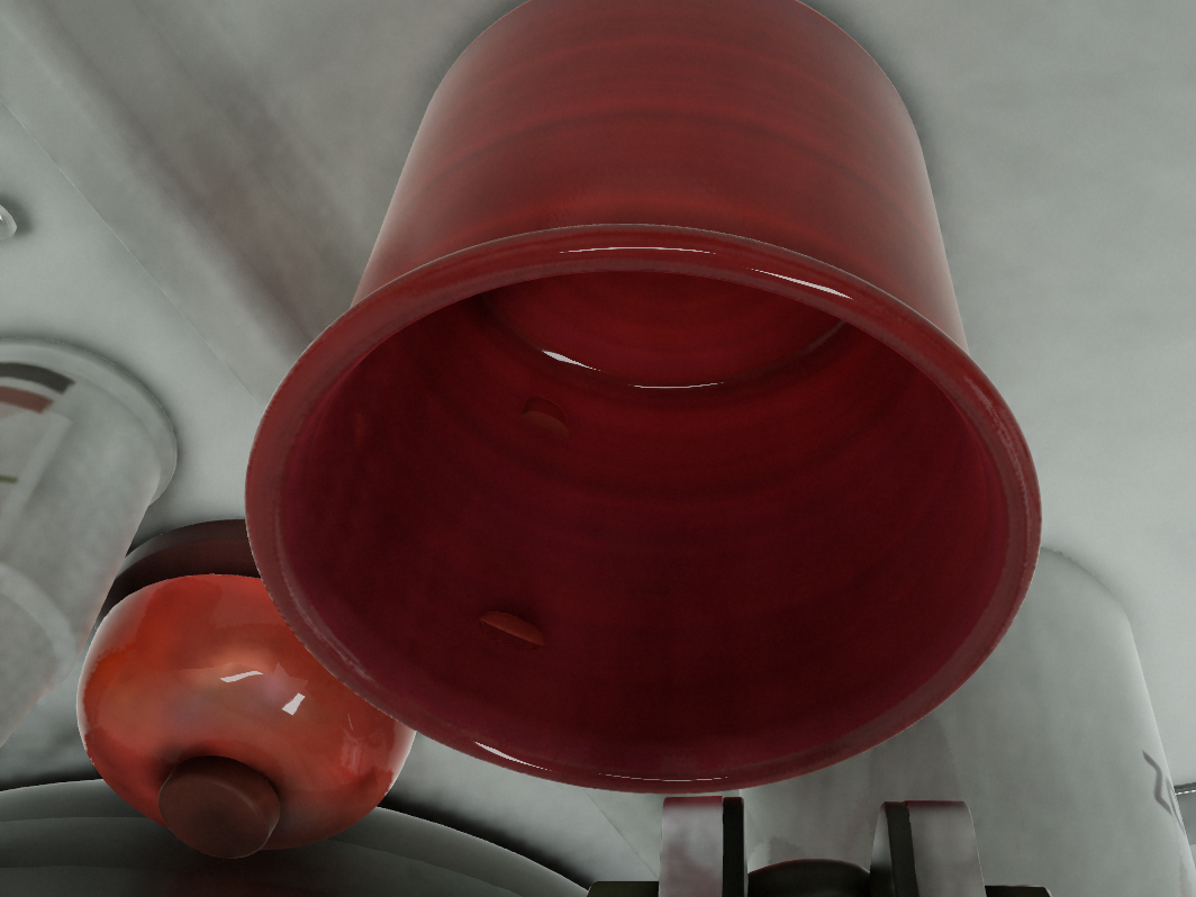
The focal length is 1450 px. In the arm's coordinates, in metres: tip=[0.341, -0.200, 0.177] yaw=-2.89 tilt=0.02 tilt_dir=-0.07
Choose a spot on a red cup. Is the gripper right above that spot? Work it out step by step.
Red cup: pixel (612, 216)
Spot straight below the gripper: (781, 113)
Error right in the image ~ -0.019 m
Error up in the image ~ 0.025 m (as if seen from straight overhead; perspective puts the point's pixel below the landing spot)
Image right, in the arm's axes = (cos(yaw), sin(yaw)) = (cos(-2.89), sin(-2.89)) = (-0.969, -0.249)
Image up, in the arm's axes = (-sin(yaw), cos(yaw)) = (0.249, -0.969)
Move = error right * image right + error up * image up = -0.019 * (-0.969, -0.249) + 0.025 * (0.249, -0.969) = (0.025, -0.019) m
New position = tip + move = (0.341, -0.200) + (0.025, -0.019) = (0.366, -0.219) m
Length of the move = sqrt(0.025**2 + (-0.019)**2) = 0.031 m
Lined up (within 0.02 m)? 0.031 >= 0.02, so no
